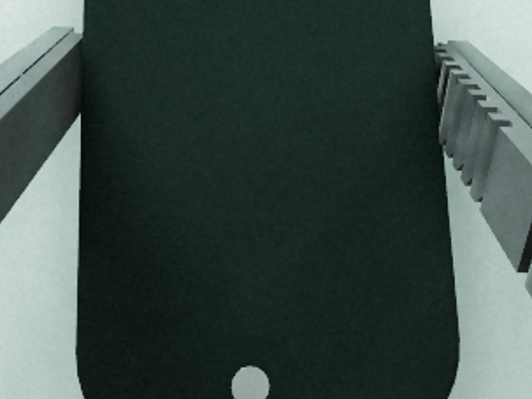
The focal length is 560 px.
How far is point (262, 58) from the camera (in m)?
0.091
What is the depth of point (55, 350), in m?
0.109
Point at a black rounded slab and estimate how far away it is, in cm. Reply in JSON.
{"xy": [276, 229], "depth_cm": 8.6}
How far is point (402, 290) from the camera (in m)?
0.085
